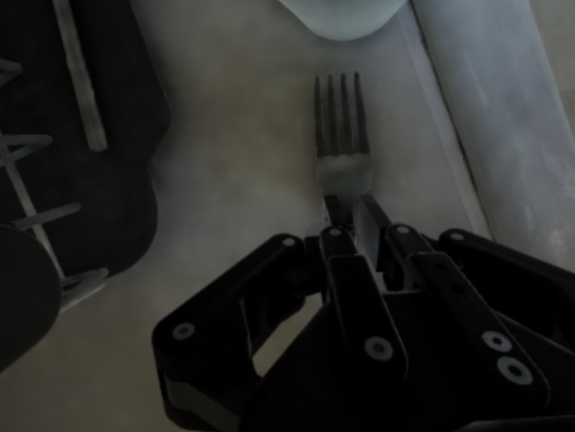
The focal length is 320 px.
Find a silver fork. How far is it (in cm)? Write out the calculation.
Location: (355, 169)
Edge pixels: (317, 161), (371, 157)
Size in pixels = √((371 − 317)² + (161 − 157)²) = 54 px
Real size ≈ 2.8 cm
Depth = focal length × real size / size in pixels = 320 × 2.8 / 54 = 16.6 cm
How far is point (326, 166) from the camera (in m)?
0.170
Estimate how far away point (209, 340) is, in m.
0.075
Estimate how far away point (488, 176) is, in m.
0.163
